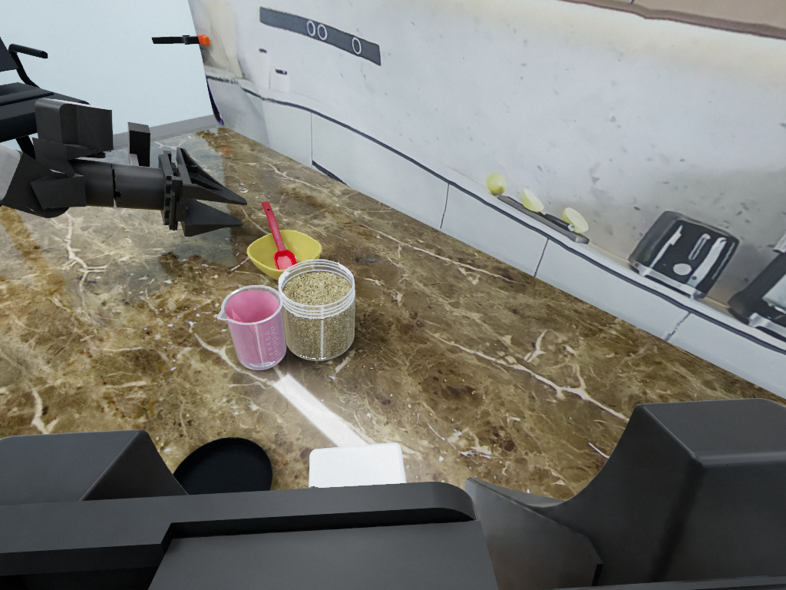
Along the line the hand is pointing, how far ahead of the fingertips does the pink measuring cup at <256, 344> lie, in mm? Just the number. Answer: 260
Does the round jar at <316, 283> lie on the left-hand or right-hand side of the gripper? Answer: left
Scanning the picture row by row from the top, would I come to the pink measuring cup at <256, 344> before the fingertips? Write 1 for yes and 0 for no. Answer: 1
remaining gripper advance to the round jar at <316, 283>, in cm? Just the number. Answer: 33.1
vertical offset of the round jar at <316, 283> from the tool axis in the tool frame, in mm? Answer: 44 down
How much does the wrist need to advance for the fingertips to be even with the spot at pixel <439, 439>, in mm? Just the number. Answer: 204
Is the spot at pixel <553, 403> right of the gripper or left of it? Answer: right
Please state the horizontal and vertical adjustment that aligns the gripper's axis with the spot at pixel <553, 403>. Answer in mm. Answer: 192 right, 162 down
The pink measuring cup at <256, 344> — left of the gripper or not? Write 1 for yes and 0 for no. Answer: 1
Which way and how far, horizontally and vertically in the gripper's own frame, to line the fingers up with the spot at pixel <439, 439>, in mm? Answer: 56 right, 167 down
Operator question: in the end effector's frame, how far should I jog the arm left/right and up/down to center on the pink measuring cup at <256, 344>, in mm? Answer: 132 left, 84 down
